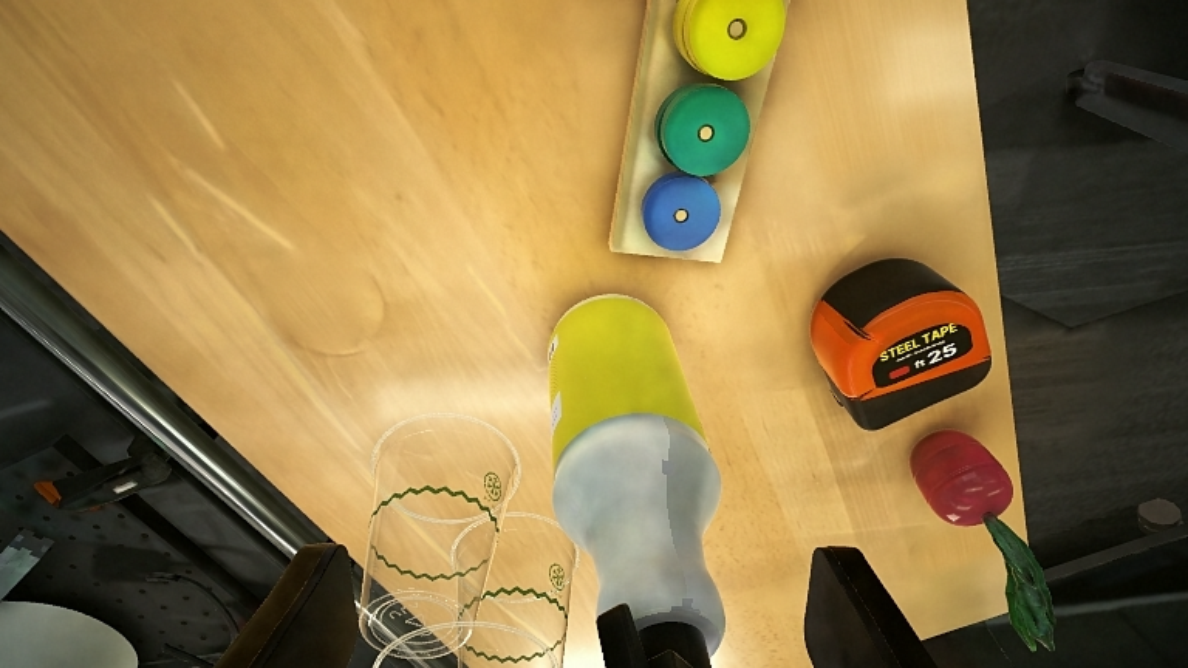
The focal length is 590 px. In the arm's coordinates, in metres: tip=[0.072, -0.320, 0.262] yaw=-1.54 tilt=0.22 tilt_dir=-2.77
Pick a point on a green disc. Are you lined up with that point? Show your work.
Green disc: pixel (724, 130)
Spot straight below the gripper: (556, 207)
Offset right in the image ≈ 0.073 m
Offset up in the image ≈ 0.043 m
Image right, in the arm's axes = (cos(yaw), sin(yaw)) = (cos(-1.54), sin(-1.54)) = (0.031, -1.000)
Image up, in the arm's axes = (-sin(yaw), cos(yaw)) = (1.000, 0.031)
Move = offset right × image right + offset up × image up = 0.073 × (0.031, -1.000) + 0.043 × (1.000, 0.031) = (0.045, -0.072) m
Goal = tip + move = (0.072, -0.320) + (0.045, -0.072) = (0.117, -0.392) m
Distance to move = √(0.045² + (-0.072)²) = 0.085 m
Lined up (within 0.02 m)? 0.085 ≥ 0.02, so no
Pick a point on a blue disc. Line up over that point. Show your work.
Blue disc: pixel (658, 229)
Spot straight below the gripper: (556, 207)
Offset right in the image ≈ 0.048 m
Offset up in the image ≈ -0.004 m
Image right, in the arm's axes = (cos(yaw), sin(yaw)) = (cos(-1.54), sin(-1.54)) = (0.031, -1.000)
Image up, in the arm's axes = (-sin(yaw), cos(yaw)) = (1.000, 0.031)
Move = offset right × image right + offset up × image up = 0.048 × (0.031, -1.000) + (-0.004) × (1.000, 0.031) = (-0.003, -0.048) m
Goal = tip + move = (0.072, -0.320) + (-0.003, -0.048) = (0.069, -0.368) m
Distance to move = √((-0.003)² + (-0.048)²) = 0.048 m
Lined up before the move (within 0.02 m)? 0.048 ≥ 0.02, so no
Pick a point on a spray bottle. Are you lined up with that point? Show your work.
Spray bottle: pixel (631, 421)
Spot straight below the gripper: (556, 207)
Offset right in the image ≈ 0.025 m
Offset up in the image ≈ -0.047 m
Image right, in the arm's axes = (cos(yaw), sin(yaw)) = (cos(-1.54), sin(-1.54)) = (0.031, -1.000)
Image up, in the arm's axes = (-sin(yaw), cos(yaw)) = (1.000, 0.031)
Move = offset right × image right + offset up × image up = 0.025 × (0.031, -1.000) + (-0.047) × (1.000, 0.031) = (-0.046, -0.026) m
Goal = tip + move = (0.072, -0.320) + (-0.046, -0.026) = (0.026, -0.346) m
Distance to move = √((-0.046)² + (-0.026)²) = 0.053 m
Lined up (within 0.02 m)? 0.053 ≥ 0.02, so no
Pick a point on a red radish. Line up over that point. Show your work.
Red radish: pixel (972, 490)
Spot straight below the gripper: (556, 207)
Offset right in the image ≈ 0.243 m
Offset up in the image ≈ -0.167 m
Image right, in the arm's axes = (cos(yaw), sin(yaw)) = (cos(-1.54), sin(-1.54)) = (0.031, -1.000)
Image up, in the arm's axes = (-sin(yaw), cos(yaw)) = (1.000, 0.031)
Move = offset right × image right + offset up × image up = 0.243 × (0.031, -1.000) + (-0.167) × (1.000, 0.031) = (-0.159, -0.248) m
Goal = tip + move = (0.072, -0.320) + (-0.159, -0.248) = (-0.087, -0.568) m
Distance to move = √((-0.159)² + (-0.248)²) = 0.295 m
Lined up before the move (within 0.02 m)? 0.295 ≥ 0.02, so no
